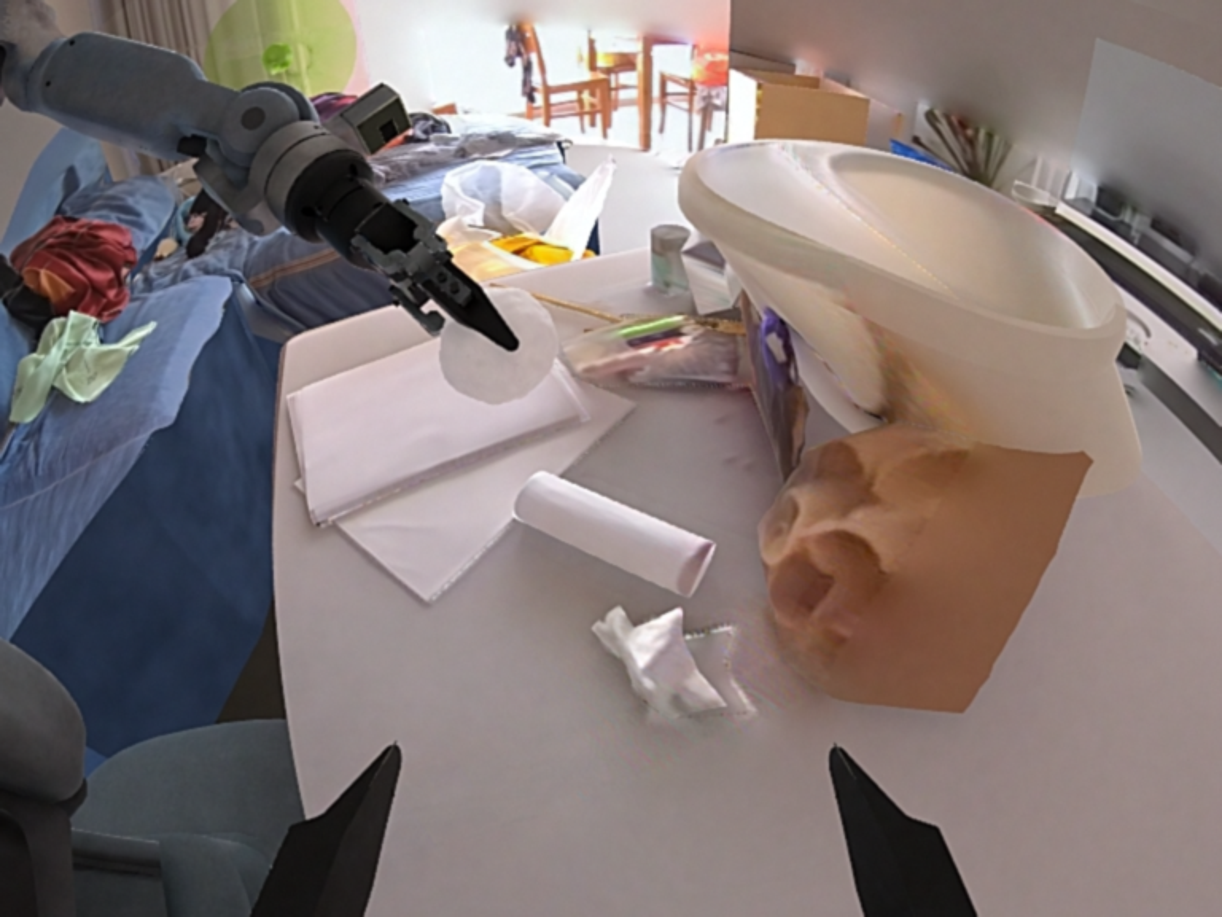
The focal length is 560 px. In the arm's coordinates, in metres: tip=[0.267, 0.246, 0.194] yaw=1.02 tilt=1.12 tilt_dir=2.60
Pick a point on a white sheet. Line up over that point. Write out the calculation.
White sheet: at (439, 535)
Spot straight below the gripper: (618, 819)
Gap right in the picture ≈ -0.125 m
Gap up in the picture ≈ 0.188 m
Picture right, in the arm's axes = (cos(yaw), sin(yaw)) = (cos(1.02), sin(1.02)) = (0.523, 0.852)
Picture up, in the arm's axes = (-sin(yaw), cos(yaw)) = (-0.852, 0.523)
Move = gap right × picture right + gap up × picture up = -0.125 × (0.523, 0.852) + 0.188 × (-0.852, 0.523) = (-0.226, -0.008) m
New position = tip + move = (0.267, 0.246) + (-0.226, -0.008) = (0.041, 0.238) m
Length of the move = √((-0.226)² + (-0.008)²) = 0.226 m
Lined up to begin with (within 0.02 m)? 0.226 ≥ 0.02, so no
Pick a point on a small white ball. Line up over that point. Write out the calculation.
Small white ball: at (532, 327)
Spot straight below the gripper: (618, 819)
Gap right in the picture ≈ -0.042 m
Gap up in the picture ≈ 0.208 m
Picture right, in the arm's axes = (cos(yaw), sin(yaw)) = (cos(1.02), sin(1.02)) = (0.523, 0.852)
Picture up, in the arm's axes = (-sin(yaw), cos(yaw)) = (-0.852, 0.523)
Move = gap right × picture right + gap up × picture up = -0.042 × (0.523, 0.852) + 0.208 × (-0.852, 0.523) = (-0.199, 0.073) m
New position = tip + move = (0.267, 0.246) + (-0.199, 0.073) = (0.068, 0.319) m
Length of the move = √((-0.199)² + 0.073²) = 0.212 m
Lined up to begin with (within 0.02 m)? 0.212 ≥ 0.02, so no
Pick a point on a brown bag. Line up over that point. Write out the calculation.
Brown bag: at (933, 610)
Spot straight below the gripper: (618, 819)
Gap right in the picture ≈ 0.184 m
Gap up in the picture ≈ 0.091 m
Picture right, in the arm's axes = (cos(yaw), sin(yaw)) = (cos(1.02), sin(1.02)) = (0.523, 0.852)
Picture up, in the arm's axes = (-sin(yaw), cos(yaw)) = (-0.852, 0.523)
Move = gap right × picture right + gap up × picture up = 0.184 × (0.523, 0.852) + 0.091 × (-0.852, 0.523) = (0.019, 0.204) m
New position = tip + move = (0.267, 0.246) + (0.019, 0.204) = (0.286, 0.450) m
Length of the move = √(0.019² + 0.204²) = 0.205 m
Lined up to begin with (within 0.02 m)? 0.205 ≥ 0.02, so no
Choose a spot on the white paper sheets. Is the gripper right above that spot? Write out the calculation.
White paper sheets: at (358, 422)
Spot straight below the gripper: (618, 819)
Gap right in the picture ≈ -0.228 m
Gap up in the picture ≈ 0.307 m
Picture right, in the arm's axes = (cos(yaw), sin(yaw)) = (cos(1.02), sin(1.02)) = (0.523, 0.852)
Picture up, in the arm's axes = (-sin(yaw), cos(yaw)) = (-0.852, 0.523)
Move = gap right × picture right + gap up × picture up = -0.228 × (0.523, 0.852) + 0.307 × (-0.852, 0.523) = (-0.381, -0.034) m
New position = tip + move = (0.267, 0.246) + (-0.381, -0.034) = (-0.114, 0.212) m
Length of the move = √((-0.381)² + (-0.034)²) = 0.383 m
Lined up (within 0.02 m)? 0.383 ≥ 0.02, so no
